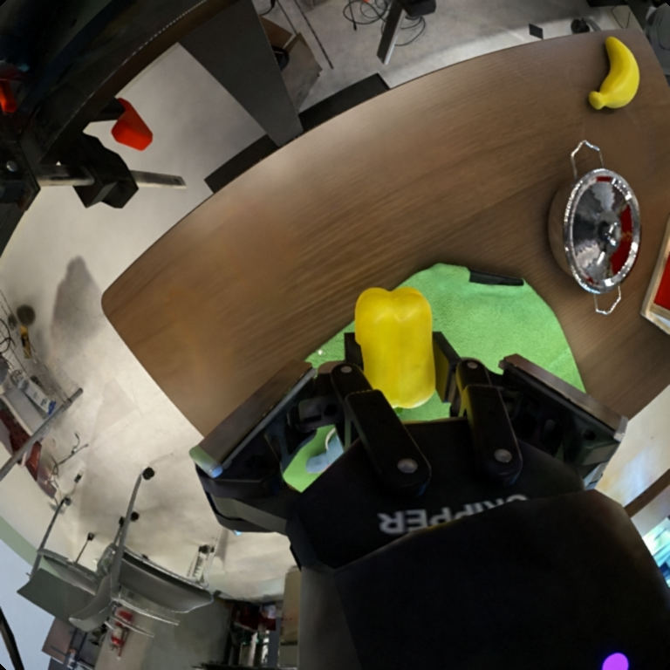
(1) Checking: how far is the yellow banana at pixel (x=611, y=98) from my camera right now? Use cm.
Solution: 14.3 centimetres
(2) How far does the camera sit from the pot at pixel (x=557, y=206)? Use cm.
Solution: 19.0 centimetres
(3) Given the spot at (x=174, y=384) and the spot at (x=375, y=33), return the one closer to the camera.
Solution: the spot at (x=174, y=384)
(4) Is distance camera to the spot at (x=420, y=256) smaller than 30 centimetres?
Solution: yes
(5) Which is the more distant of the spot at (x=182, y=250) and the spot at (x=324, y=511)?
Solution: the spot at (x=182, y=250)
